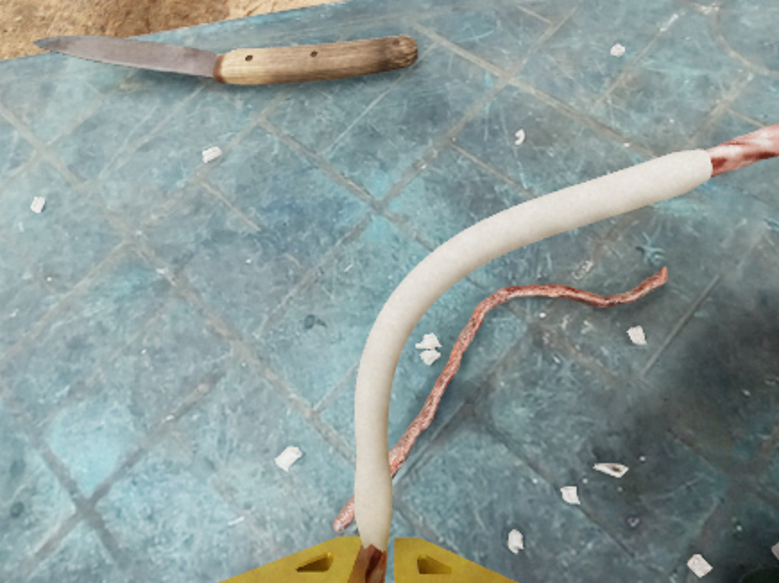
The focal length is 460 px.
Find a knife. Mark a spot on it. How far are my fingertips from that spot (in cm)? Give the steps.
Where the fingertips would meet: pixel (378, 559), depth: about 8.5 cm
Knife: pixel (375, 52), depth: about 23.1 cm
Ahead = object depth - fingertip depth = 23.1 - 8.5 = 14.6 cm
Right of the fingertips: about -1.3 cm
Down from the fingertips: about -17.8 cm
Total distance = sqrt(ahead^2 + right^2 + down^2) = sqrt(14.6^2 + (-1.3)^2 + (-17.8)^2) = 23.1 cm
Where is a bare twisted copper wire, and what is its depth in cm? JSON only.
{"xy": [414, 430], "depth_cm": 17.4}
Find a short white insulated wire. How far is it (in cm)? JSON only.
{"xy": [389, 337], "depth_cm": 6.4}
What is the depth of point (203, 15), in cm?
142.9
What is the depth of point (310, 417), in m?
0.190
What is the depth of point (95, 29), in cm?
143.8
